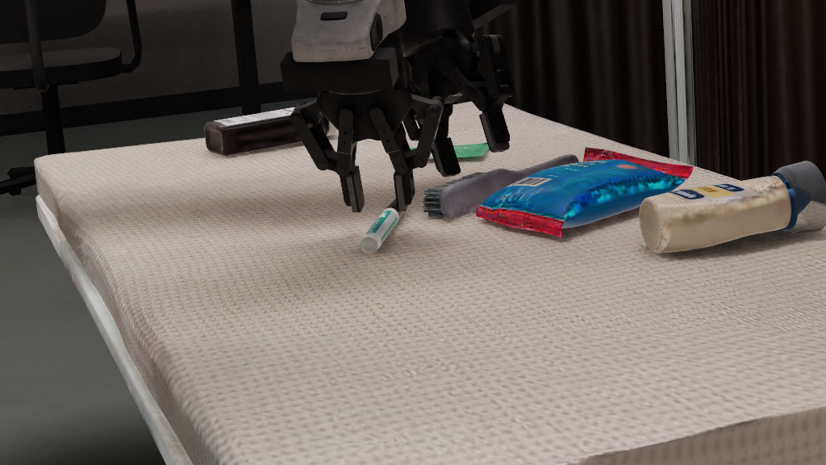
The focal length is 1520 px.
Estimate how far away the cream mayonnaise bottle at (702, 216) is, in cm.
121.6
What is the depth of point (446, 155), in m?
1.471
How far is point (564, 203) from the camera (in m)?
1.301
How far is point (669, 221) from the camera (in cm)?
119.9
